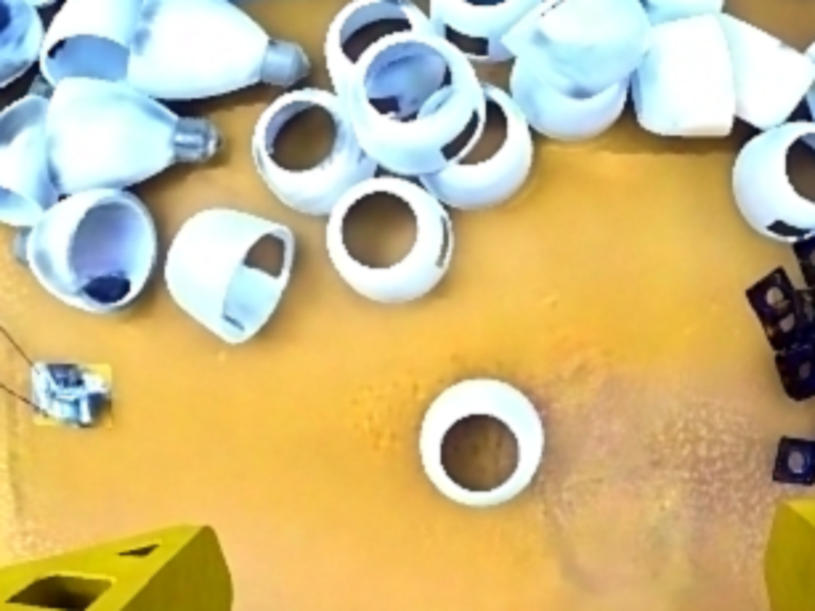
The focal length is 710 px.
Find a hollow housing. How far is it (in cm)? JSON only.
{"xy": [237, 306], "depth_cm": 38.9}
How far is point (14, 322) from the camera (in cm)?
40.1
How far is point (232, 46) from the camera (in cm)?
35.7
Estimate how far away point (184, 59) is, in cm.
34.7
